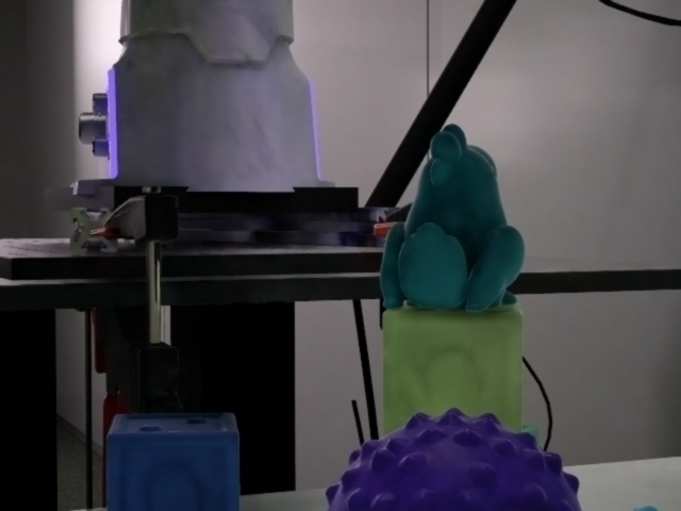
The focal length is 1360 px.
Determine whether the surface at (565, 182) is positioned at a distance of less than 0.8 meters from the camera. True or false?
false
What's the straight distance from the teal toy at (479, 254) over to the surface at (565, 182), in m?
~1.20 meters
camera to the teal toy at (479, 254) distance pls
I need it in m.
~0.52 meters
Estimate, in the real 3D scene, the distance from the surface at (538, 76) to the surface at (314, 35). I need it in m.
~0.79 meters
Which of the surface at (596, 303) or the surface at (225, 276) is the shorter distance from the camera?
the surface at (225, 276)
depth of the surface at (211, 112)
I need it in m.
~0.88 meters
